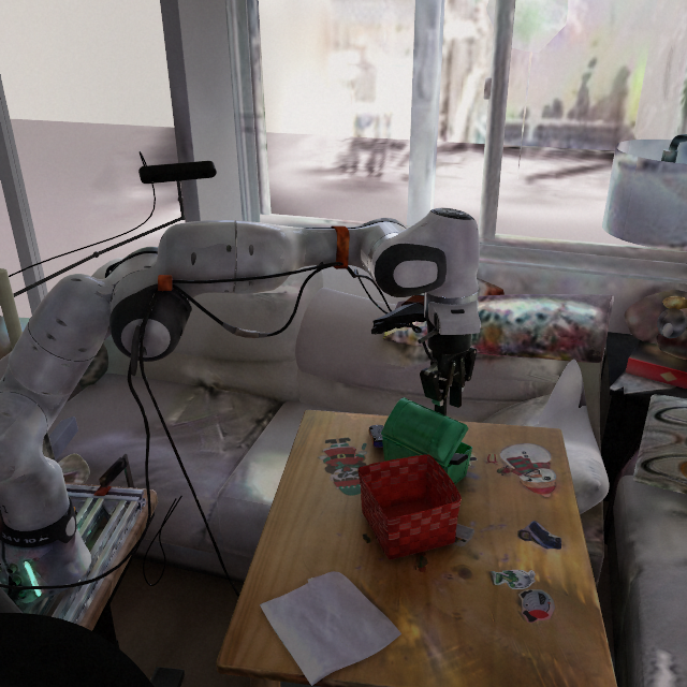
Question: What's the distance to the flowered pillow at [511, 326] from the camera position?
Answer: 2280 millimeters

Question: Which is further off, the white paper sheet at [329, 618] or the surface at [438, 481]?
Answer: The surface at [438, 481]

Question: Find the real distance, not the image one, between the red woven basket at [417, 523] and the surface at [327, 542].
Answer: 152 millimeters

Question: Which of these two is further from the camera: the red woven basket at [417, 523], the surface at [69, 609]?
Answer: The surface at [69, 609]

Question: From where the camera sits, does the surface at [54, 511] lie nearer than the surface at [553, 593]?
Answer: No

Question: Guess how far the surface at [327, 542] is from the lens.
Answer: 1105 millimeters

